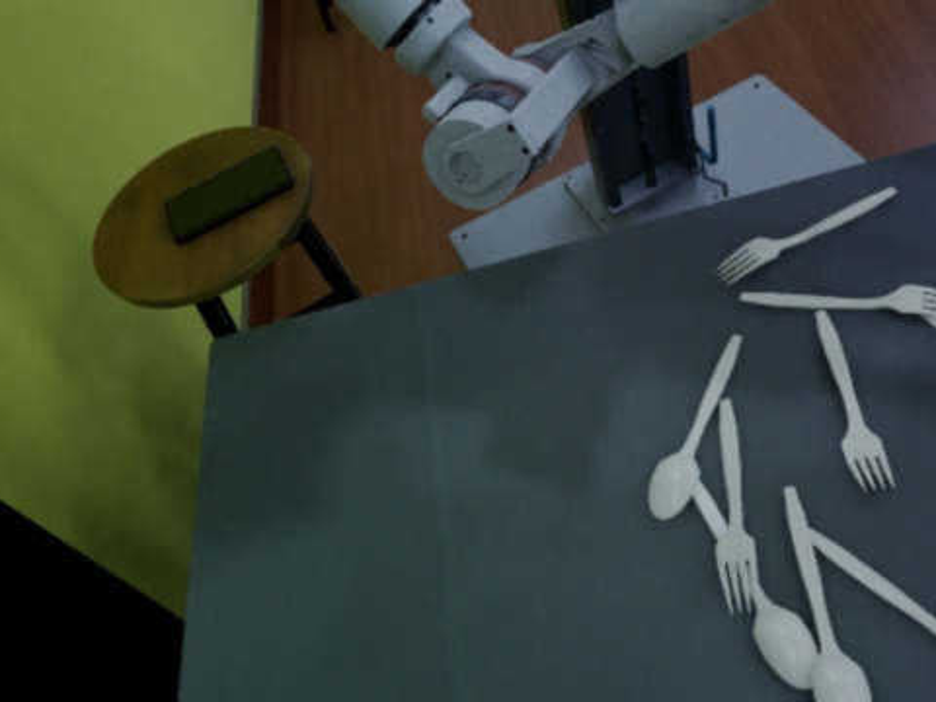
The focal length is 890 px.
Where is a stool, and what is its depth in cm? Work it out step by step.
Position in the image: (209, 264)
Edges: (95, 267), (309, 208)
Size in the image = √((309 − 95)² + (267 − 208)²) = 222 px
True size ≈ 28.6 cm
Depth = focal length × true size / size in the image = 890 × 28.6 / 222 = 114.7 cm
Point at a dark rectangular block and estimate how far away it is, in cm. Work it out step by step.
Position in the image: (248, 174)
Edges: (168, 226), (288, 164)
Size in the image = √((288 − 168)² + (226 − 164)²) = 135 px
True size ≈ 16.8 cm
Depth = focal length × true size / size in the image = 890 × 16.8 / 135 = 110.8 cm
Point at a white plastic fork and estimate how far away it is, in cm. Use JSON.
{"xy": [775, 246], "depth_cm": 75.8}
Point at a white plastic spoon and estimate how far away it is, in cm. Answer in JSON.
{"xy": [849, 683], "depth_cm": 54.7}
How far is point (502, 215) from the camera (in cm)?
138.2
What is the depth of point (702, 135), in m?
1.364
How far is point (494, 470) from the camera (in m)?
0.719
